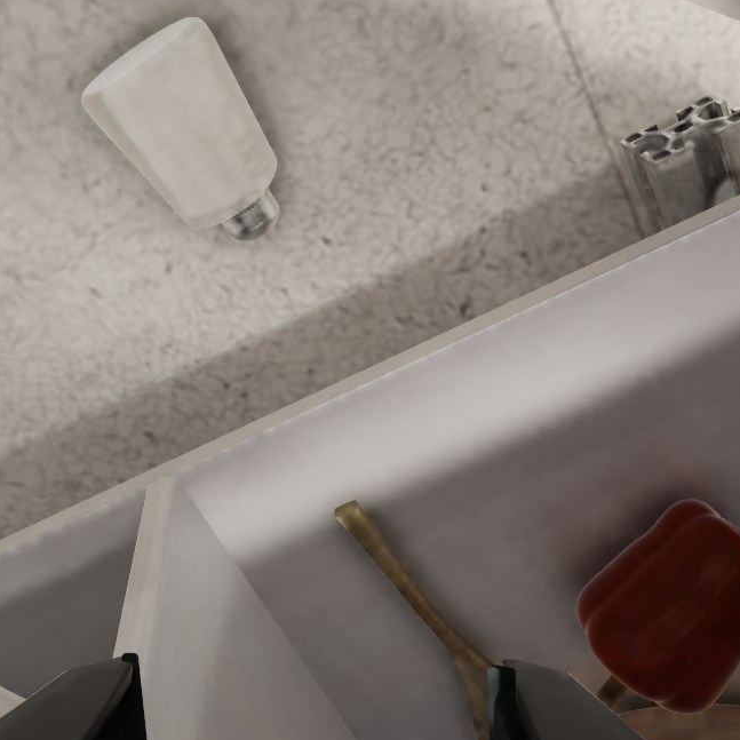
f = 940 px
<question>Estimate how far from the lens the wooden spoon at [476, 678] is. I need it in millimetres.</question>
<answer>323 millimetres</answer>
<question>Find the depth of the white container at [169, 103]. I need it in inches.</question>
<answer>12.0 inches</answer>
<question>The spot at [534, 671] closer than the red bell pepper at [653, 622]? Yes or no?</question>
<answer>yes</answer>
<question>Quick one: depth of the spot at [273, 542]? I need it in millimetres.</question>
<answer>297 millimetres</answer>
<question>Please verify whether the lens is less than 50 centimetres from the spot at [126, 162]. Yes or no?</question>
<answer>yes</answer>
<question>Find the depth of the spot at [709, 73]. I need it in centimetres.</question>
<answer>36.4 centimetres</answer>
